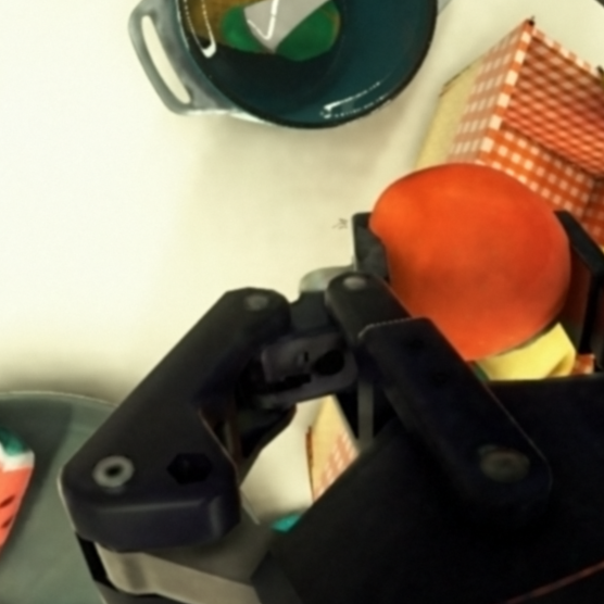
How far apart, point to point, are the blue pot at (x=165, y=19) and the point at (x=388, y=307)? Measure in centimeters.
Answer:
17.2
What's the camera depth reading for the blue pot at (x=165, y=19)? Measure in centimeters.
Answer:
23.1
In terms of distance from the camera, does the point at (x=272, y=489) exceed the point at (x=285, y=343)?
Answer:
yes
Find the distance between the point at (x=64, y=426) and the camera. Measure in centimeters.
Answer:
33.5
Is the point at (x=430, y=133) in front of the point at (x=520, y=324), as seen from the camera?
Answer:
no
